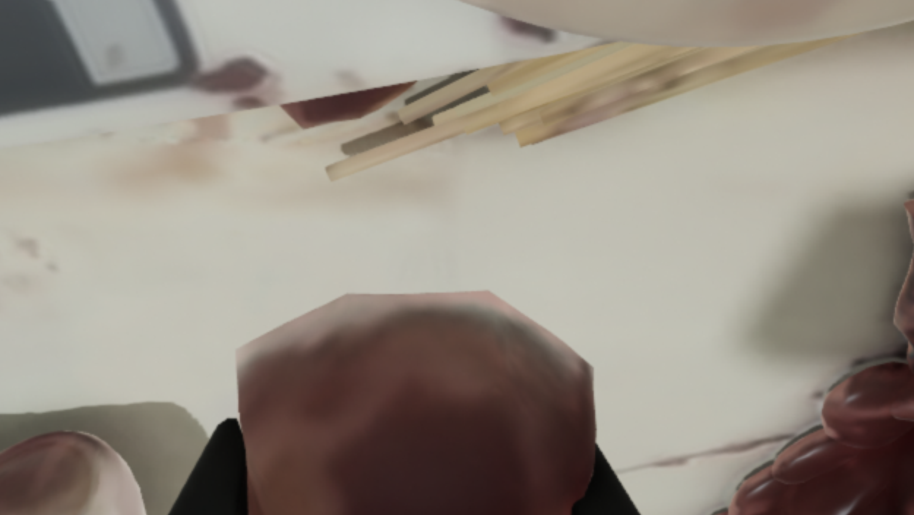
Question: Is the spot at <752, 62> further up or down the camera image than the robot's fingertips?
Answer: up

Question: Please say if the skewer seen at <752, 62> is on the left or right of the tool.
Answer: right

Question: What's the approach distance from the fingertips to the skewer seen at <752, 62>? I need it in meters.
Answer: 0.085

